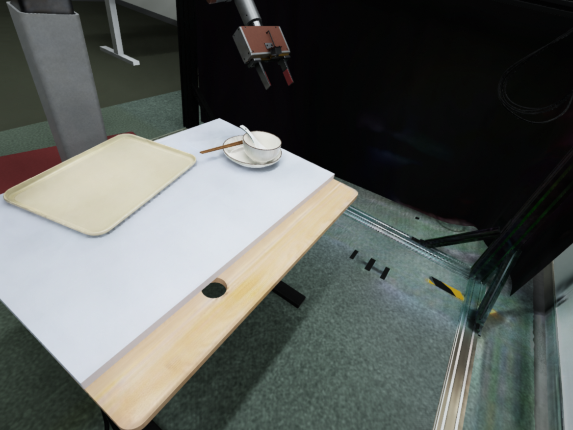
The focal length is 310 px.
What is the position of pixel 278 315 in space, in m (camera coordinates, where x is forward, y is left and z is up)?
(1.262, 0.030, -0.411)

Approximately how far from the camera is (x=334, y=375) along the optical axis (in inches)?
43.85

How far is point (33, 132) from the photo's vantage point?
1.977m

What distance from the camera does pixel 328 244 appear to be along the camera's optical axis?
162.2cm

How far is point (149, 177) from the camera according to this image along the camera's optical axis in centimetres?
82.1

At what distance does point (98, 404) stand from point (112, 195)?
460 mm

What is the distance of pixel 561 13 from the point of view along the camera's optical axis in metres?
0.978

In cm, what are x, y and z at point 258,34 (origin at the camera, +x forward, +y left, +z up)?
(87.4, 8.0, 51.1)

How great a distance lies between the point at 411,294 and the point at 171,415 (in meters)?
1.095

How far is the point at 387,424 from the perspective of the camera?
40.14 inches

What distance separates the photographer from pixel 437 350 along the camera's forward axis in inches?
49.32

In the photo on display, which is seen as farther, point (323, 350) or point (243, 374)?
point (323, 350)

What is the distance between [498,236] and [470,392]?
69.2cm

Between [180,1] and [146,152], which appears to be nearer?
[146,152]

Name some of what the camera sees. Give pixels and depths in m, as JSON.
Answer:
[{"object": "beige tray", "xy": [83, 185], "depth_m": 0.757}]

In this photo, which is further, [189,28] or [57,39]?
[189,28]

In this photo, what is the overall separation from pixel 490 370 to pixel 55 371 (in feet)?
5.141

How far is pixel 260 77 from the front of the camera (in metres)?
0.890
